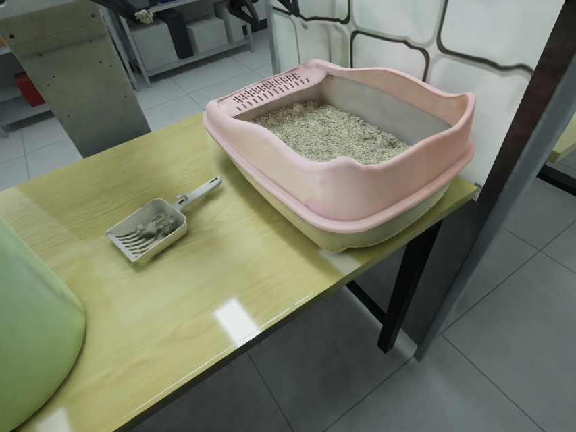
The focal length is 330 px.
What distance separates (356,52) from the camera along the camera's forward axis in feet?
2.236

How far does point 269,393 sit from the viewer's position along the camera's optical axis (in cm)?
108.9

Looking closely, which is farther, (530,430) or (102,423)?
(530,430)

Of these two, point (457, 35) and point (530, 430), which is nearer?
point (457, 35)

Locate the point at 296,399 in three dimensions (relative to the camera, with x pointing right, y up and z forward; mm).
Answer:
(26, -595, 1071)

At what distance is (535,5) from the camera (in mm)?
406

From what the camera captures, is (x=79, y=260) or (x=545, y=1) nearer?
(x=545, y=1)

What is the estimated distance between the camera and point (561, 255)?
1.354 m

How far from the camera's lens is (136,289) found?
506mm

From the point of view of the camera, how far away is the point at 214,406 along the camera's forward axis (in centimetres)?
107.5

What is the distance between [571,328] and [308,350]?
0.909 metres

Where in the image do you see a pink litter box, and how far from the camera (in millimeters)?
(400,104), 620 millimeters

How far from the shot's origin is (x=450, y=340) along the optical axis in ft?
3.806

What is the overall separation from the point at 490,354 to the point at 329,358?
53.8cm

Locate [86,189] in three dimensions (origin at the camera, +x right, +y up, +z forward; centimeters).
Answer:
(-42.5, 5.6, 68.4)

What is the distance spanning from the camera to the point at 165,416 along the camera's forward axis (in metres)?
1.064

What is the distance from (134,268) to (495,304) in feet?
4.132

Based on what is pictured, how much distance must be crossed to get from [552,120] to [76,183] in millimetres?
854

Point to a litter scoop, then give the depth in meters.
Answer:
[147, 210], 0.598 meters
